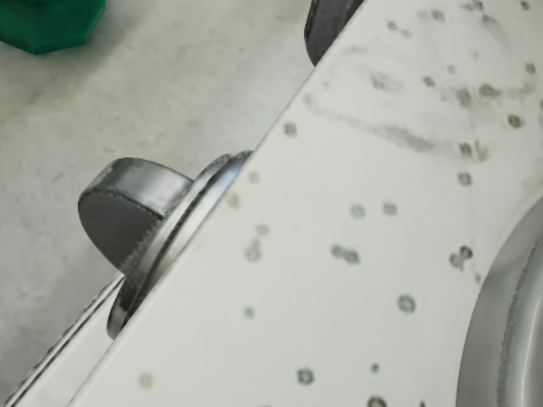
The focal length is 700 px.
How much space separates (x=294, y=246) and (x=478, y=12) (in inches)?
2.68

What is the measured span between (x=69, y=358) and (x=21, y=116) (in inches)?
22.56

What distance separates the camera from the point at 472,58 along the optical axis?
0.136 m

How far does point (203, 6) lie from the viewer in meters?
0.861

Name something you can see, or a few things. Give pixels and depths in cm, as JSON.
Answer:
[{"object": "oven knob", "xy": [122, 205], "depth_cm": 14.6}]

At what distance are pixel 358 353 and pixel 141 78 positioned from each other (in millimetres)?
727

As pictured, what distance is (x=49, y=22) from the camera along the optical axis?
0.774 m

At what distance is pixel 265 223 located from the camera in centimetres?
11.0

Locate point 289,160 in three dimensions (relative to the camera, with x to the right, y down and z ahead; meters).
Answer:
(0.003, -0.007, 0.116)

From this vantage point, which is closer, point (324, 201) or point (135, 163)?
point (324, 201)

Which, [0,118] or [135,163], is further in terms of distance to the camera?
[0,118]

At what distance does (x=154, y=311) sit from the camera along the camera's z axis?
100mm

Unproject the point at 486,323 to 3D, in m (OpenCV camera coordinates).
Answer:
(0.033, 0.018, 0.105)

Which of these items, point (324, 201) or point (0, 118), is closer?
point (324, 201)

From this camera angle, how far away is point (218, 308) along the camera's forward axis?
0.102 m

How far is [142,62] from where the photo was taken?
0.806 meters

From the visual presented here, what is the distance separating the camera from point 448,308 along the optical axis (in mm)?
110

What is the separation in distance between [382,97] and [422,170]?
0.016 m
